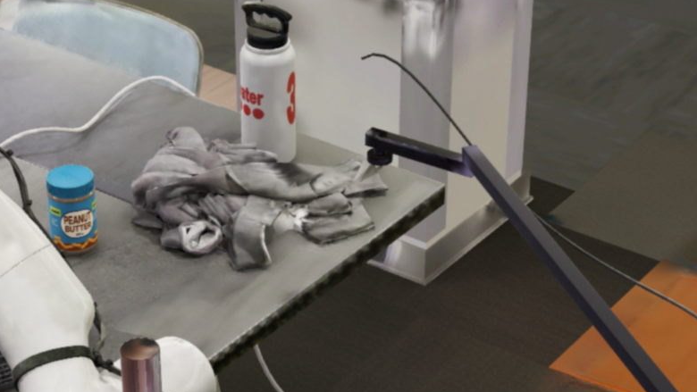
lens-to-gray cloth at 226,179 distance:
2.85 m
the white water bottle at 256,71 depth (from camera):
2.97 m
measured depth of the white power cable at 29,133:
3.10 m
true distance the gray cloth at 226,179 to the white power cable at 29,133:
0.44 m
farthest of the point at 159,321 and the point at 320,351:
the point at 320,351
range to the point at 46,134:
3.17 m
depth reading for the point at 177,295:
2.73 m
